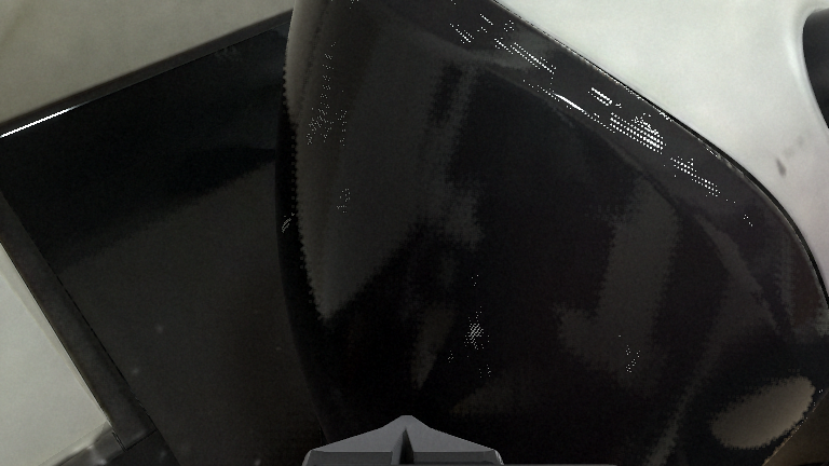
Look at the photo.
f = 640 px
<question>To point the jaws dead-on at the surface at column 341, row 391, how much should they move horizontally and vertically in the gripper's own frame?
1. 2.5 centimeters to the right and 0.1 centimeters up
2. 2.5 centimeters to the left and 0.1 centimeters up</question>
<answer>2</answer>
<question>How far is it from the fingertips to the surface at column 186, row 264?
1. 35.3 centimeters
2. 21.9 centimeters</question>
<answer>1</answer>
<question>Looking at the gripper, is the surface at column 306, row 112 off to its left or its right?
1. right
2. left</question>
<answer>2</answer>
<question>How much higher or lower than the tool line is the surface at column 306, row 112, as seen by the wrist camera?
1. 10.6 centimeters up
2. 10.6 centimeters down</question>
<answer>1</answer>
<question>How far forward of the tool tip is the surface at column 341, row 391, along the tool axis?
1. 3.0 centimeters
2. 2.0 centimeters
3. 4.6 centimeters
4. 1.3 centimeters</question>
<answer>1</answer>
